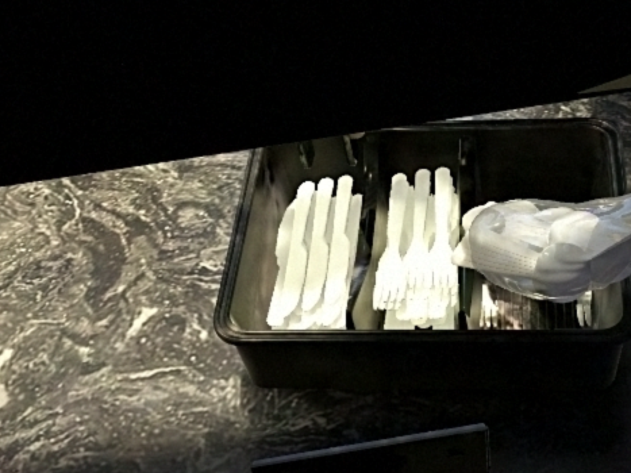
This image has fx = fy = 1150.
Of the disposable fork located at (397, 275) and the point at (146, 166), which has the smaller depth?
the disposable fork located at (397, 275)

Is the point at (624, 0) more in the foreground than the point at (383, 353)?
yes

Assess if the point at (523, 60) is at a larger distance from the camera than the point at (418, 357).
no

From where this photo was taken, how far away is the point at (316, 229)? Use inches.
37.6 inches

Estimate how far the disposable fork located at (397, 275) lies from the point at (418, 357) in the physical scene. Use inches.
3.1 inches

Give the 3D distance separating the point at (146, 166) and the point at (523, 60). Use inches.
29.7 inches

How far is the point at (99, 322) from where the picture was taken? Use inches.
38.4 inches

